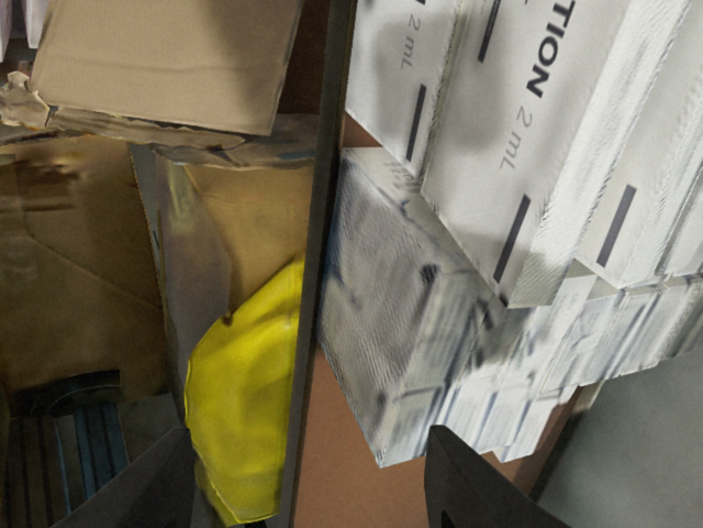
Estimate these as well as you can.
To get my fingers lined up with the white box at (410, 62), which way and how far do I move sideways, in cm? Right: 4.1cm
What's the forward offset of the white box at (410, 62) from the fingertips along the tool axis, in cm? 17.0cm
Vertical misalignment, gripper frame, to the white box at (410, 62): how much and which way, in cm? Up: 4.9cm
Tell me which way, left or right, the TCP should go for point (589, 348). Right
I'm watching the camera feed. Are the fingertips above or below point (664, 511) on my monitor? Above
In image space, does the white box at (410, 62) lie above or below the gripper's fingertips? Above
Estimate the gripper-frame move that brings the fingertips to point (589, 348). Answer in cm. Right: 14.8cm, down: 10.3cm, forward: 18.6cm
